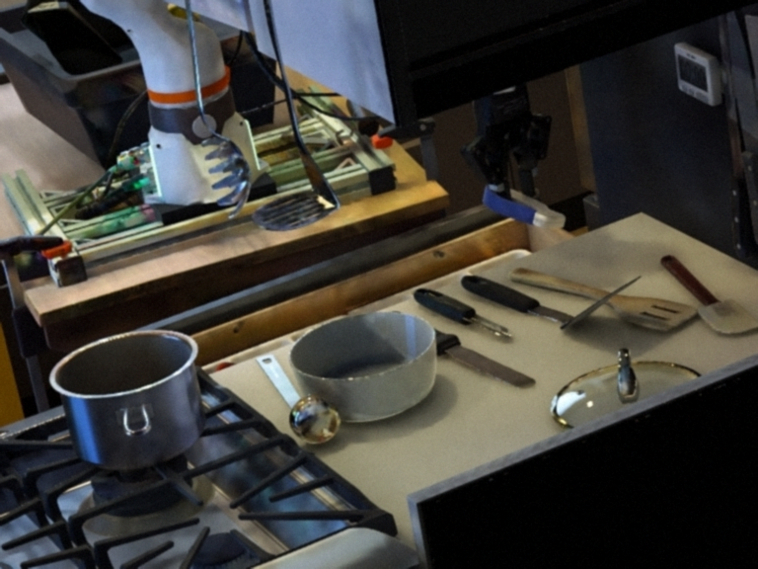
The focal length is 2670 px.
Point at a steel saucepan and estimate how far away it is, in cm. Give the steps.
Location: (127, 398)
Opposite edges: (67, 422), (197, 379)
Size in the image = √((197 - 67)² + (422 - 379)²) = 137 px
True size ≈ 15.5 cm
Depth = focal length · true size / size in the image = 2670 · 15.5 / 137 = 302.1 cm
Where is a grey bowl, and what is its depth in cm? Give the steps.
Location: (402, 359)
Opposite edges: (296, 381), (436, 353)
Size in the image = √((436 - 296)² + (381 - 353)²) = 143 px
True size ≈ 16.7 cm
Depth = focal length · true size / size in the image = 2670 · 16.7 / 143 = 311.8 cm
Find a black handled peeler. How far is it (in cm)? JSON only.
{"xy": [437, 298], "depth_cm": 334.6}
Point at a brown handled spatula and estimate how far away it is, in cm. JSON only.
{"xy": [714, 314], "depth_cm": 320.5}
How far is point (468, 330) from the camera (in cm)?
330.0
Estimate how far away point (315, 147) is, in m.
3.933
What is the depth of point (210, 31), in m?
3.697
